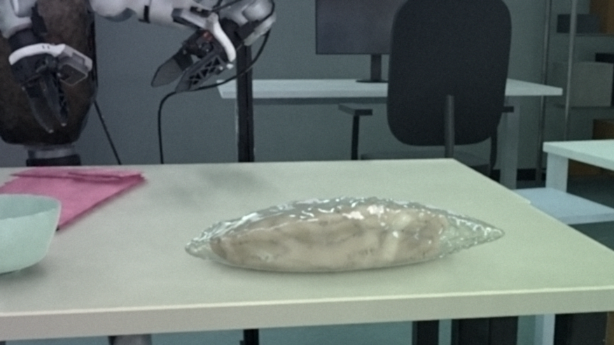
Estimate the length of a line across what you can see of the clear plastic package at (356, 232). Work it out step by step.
Physical size ≈ 29.8 cm
Opposite edges: (185, 246), (485, 222)
Apparent size = √((485 − 185)² + (246 − 222)²) = 301 px
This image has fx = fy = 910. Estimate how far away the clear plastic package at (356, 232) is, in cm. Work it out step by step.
Distance = focal length × physical size ÷ apparent size = 910 × 29.8 ÷ 301 = 90.1 cm
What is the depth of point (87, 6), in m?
1.550
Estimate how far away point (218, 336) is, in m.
3.038
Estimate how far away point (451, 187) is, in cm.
133.7
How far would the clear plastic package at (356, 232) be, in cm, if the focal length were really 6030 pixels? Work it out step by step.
Distance = focal length × physical size ÷ apparent size = 6030 × 29.8 ÷ 301 = 597.0 cm
